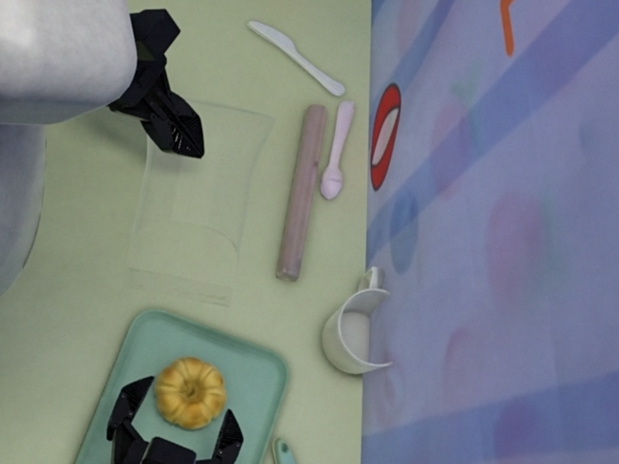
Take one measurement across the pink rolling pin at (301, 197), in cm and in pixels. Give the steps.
Physical span ≈ 25.8 cm
Opposite edges: (287, 280), (318, 104)
Span in pixels = √((318 − 287)² + (280 − 104)²) = 179 px
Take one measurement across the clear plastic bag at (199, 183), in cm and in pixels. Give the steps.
Physical span ≈ 26.8 cm
Opposite edges: (175, 296), (217, 102)
Span in pixels = √((217 − 175)² + (296 − 102)²) = 198 px
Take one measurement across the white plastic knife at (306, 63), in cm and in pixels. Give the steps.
Physical span ≈ 16.7 cm
Opposite edges: (254, 21), (343, 92)
Span in pixels = √((343 − 254)² + (92 − 21)²) = 114 px
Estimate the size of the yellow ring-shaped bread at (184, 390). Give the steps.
Physical span ≈ 9.1 cm
Opposite edges: (157, 378), (223, 407)
Span in pixels = √((223 − 157)² + (407 − 378)²) = 72 px
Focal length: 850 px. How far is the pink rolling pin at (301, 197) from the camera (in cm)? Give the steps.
Depth = focal length × physical span ÷ span in pixels = 850 × 25.8 ÷ 179 = 122.5 cm
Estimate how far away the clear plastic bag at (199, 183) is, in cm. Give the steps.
Depth = focal length × physical span ÷ span in pixels = 850 × 26.8 ÷ 198 = 115.1 cm
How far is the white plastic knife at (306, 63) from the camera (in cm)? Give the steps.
Depth = focal length × physical span ÷ span in pixels = 850 × 16.7 ÷ 114 = 124.5 cm
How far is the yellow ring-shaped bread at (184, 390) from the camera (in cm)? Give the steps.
Depth = focal length × physical span ÷ span in pixels = 850 × 9.1 ÷ 72 = 107.4 cm
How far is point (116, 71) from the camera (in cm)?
44.1
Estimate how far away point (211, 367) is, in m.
1.063
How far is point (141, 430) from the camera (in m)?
1.080
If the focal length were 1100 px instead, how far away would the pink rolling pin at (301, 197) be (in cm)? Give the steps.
Depth = focal length × physical span ÷ span in pixels = 1100 × 25.8 ÷ 179 = 158.5 cm
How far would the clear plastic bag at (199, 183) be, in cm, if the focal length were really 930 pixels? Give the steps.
Depth = focal length × physical span ÷ span in pixels = 930 × 26.8 ÷ 198 = 125.9 cm
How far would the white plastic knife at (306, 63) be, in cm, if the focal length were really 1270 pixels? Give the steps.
Depth = focal length × physical span ÷ span in pixels = 1270 × 16.7 ÷ 114 = 186.0 cm
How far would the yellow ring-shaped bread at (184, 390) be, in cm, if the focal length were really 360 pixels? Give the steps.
Depth = focal length × physical span ÷ span in pixels = 360 × 9.1 ÷ 72 = 45.5 cm
